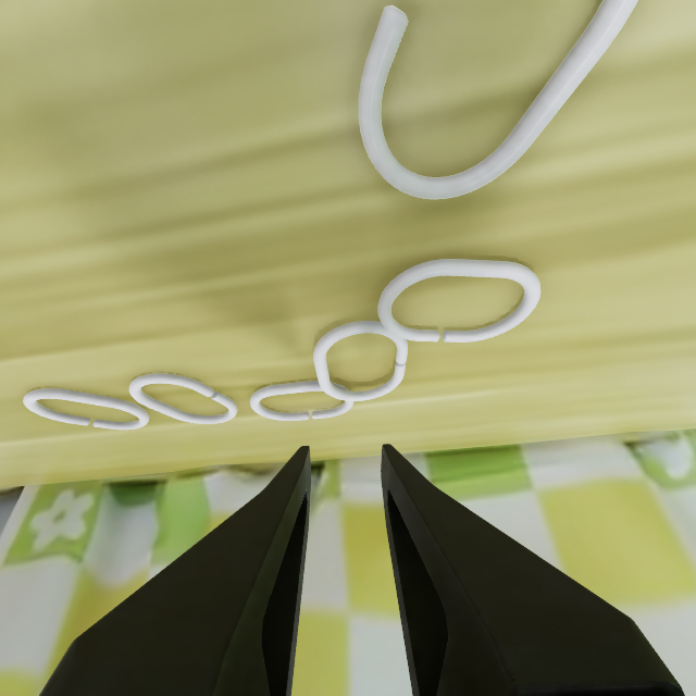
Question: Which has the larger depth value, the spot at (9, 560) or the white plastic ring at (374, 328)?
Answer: spot at (9, 560)

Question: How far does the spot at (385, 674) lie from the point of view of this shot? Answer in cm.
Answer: 19.4

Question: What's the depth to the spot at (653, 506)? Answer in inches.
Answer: 8.5

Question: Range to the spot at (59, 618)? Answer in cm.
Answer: 24.7

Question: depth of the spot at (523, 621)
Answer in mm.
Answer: 40

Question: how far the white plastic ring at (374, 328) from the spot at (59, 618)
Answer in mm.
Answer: 339

